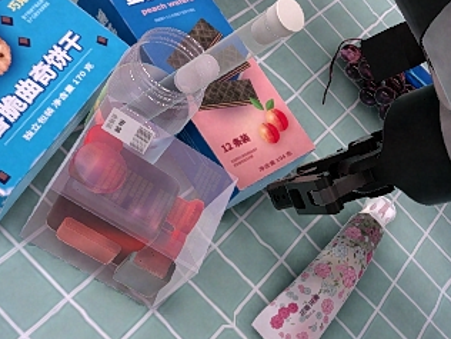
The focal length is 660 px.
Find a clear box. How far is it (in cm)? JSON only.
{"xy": [104, 226], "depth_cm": 40.9}
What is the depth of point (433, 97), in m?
0.385
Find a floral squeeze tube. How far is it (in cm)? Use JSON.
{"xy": [313, 303], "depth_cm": 53.6}
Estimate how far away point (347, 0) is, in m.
0.756
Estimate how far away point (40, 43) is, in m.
0.465
